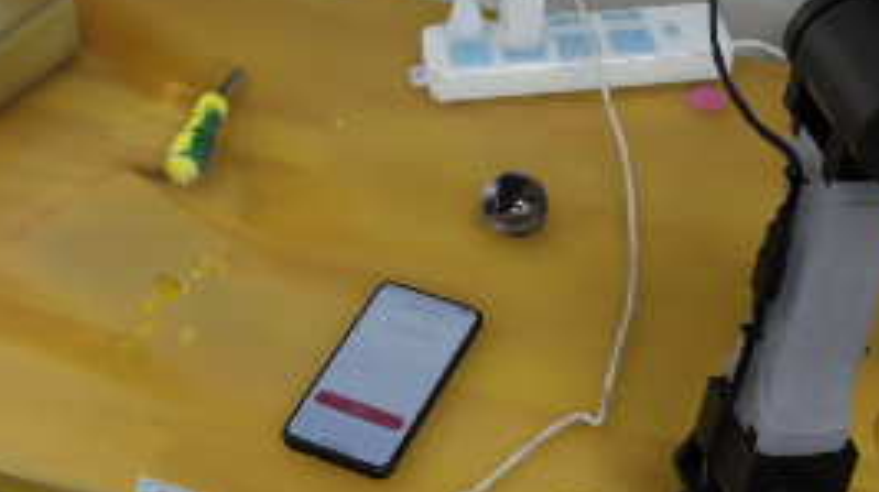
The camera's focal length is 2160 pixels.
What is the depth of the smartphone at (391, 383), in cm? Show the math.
Actual size: about 7.9 cm
Endpoints: (336, 350), (432, 409)
Size in pixels = sqrt((432 - 336)^2 + (409 - 350)^2) = 113 px
Depth = focal length * actual size / size in pixels = 2160 * 7.9 / 113 = 151.0 cm
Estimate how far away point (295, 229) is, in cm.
158.8
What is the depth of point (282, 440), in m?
1.416
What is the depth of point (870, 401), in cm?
140.9
